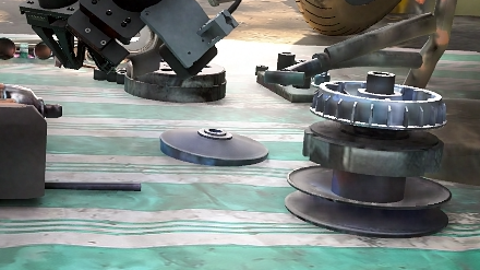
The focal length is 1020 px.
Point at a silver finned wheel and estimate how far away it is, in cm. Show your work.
Location: (358, 110)
Edge pixels: (313, 100), (445, 113)
Size in pixels = √((445 - 313)² + (113 - 100)²) = 133 px
Real size ≈ 11.1 cm
Distance from the camera = focal length · real size / size in pixels = 1020 · 11.1 / 133 = 85.1 cm
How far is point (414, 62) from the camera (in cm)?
108.9
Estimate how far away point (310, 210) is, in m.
0.90
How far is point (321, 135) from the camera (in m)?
0.88
